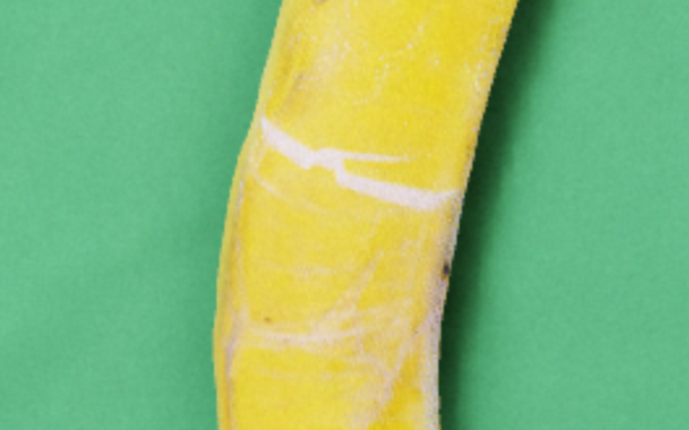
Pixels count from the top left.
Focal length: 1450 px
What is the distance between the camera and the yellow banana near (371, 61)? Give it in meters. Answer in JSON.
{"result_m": 0.191}

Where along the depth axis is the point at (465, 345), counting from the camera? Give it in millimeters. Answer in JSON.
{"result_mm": 224}

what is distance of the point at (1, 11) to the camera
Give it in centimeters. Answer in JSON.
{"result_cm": 22.0}

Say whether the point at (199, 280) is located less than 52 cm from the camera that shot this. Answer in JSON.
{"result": true}

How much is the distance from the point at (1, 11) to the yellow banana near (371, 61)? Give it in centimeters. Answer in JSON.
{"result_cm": 6.4}

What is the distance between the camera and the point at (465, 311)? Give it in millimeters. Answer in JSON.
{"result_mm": 224}

